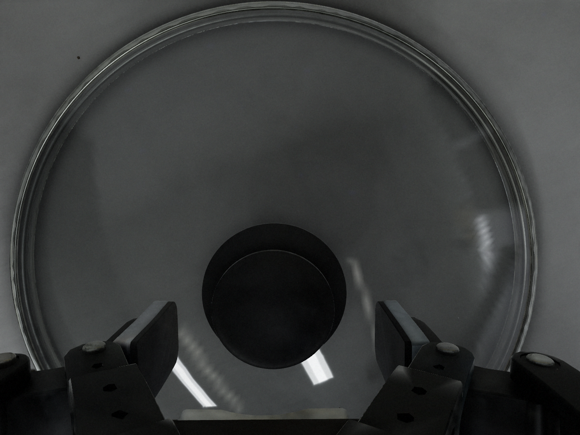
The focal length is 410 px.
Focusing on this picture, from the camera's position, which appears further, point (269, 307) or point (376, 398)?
point (269, 307)

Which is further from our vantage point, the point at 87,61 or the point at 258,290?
the point at 87,61

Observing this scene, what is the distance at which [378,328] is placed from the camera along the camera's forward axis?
138mm

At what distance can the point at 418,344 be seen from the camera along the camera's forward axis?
0.348ft

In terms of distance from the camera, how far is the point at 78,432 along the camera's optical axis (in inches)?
2.38

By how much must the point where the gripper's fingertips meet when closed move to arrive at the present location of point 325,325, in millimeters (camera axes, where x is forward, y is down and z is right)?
(3, 3, 18)

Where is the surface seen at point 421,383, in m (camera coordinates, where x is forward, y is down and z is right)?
(0.075, 0.030, 0.024)

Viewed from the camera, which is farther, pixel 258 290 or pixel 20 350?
pixel 20 350

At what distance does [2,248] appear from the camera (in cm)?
20.3

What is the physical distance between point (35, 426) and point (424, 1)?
21.1 centimetres

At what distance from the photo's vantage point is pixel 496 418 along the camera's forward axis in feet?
0.294

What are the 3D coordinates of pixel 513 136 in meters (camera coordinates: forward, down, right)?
(0.199, -0.039, 0.107)

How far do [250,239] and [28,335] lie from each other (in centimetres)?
12.1

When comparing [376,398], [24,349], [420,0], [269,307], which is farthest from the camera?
[24,349]

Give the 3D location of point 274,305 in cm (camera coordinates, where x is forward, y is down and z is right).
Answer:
(14.5, 3.1, -0.5)

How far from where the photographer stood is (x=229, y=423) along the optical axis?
0.234 ft

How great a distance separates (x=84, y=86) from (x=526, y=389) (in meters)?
0.192

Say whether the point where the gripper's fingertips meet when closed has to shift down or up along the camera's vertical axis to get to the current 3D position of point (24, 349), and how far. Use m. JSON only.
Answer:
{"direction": "down", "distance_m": 0.030}

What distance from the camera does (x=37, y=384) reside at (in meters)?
0.092

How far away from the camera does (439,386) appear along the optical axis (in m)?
0.074

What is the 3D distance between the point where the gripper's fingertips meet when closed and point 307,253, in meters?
0.030

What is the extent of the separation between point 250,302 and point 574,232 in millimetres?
168

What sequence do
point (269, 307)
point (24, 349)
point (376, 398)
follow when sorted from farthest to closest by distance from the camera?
point (24, 349), point (269, 307), point (376, 398)

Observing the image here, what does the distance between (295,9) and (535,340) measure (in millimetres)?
200

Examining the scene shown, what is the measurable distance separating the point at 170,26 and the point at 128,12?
0.091 feet

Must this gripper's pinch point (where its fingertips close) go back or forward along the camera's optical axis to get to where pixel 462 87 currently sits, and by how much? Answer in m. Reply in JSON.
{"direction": "forward", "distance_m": 0.032}

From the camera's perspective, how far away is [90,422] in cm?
6.3
